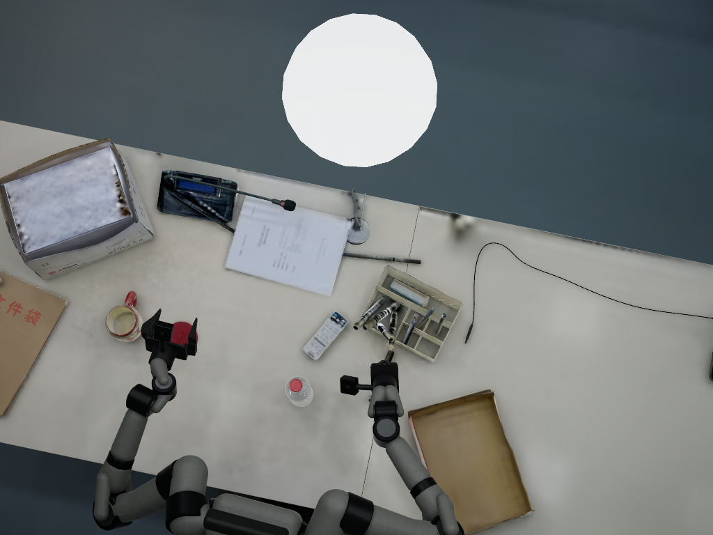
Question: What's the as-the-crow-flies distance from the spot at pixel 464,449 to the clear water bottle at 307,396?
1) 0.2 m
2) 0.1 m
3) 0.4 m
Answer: 3

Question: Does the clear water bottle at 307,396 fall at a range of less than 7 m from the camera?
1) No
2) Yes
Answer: 2

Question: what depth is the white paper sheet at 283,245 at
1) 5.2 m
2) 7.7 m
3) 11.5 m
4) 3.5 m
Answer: 4

